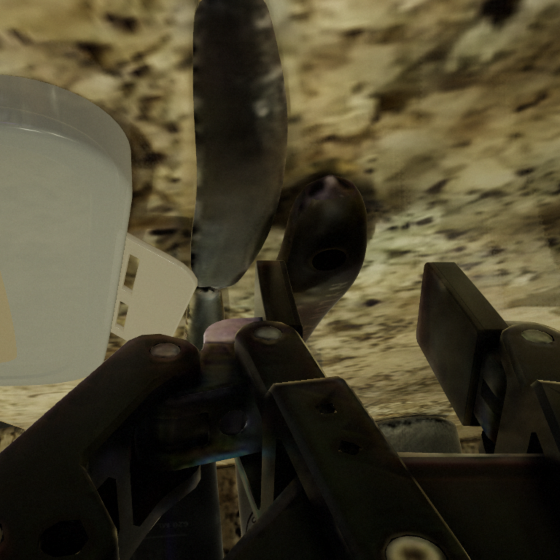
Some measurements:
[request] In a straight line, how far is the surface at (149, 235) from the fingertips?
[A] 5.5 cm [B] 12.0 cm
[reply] A
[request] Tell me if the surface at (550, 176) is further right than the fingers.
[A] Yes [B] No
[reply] A
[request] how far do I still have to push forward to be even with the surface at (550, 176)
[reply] 1.3 cm
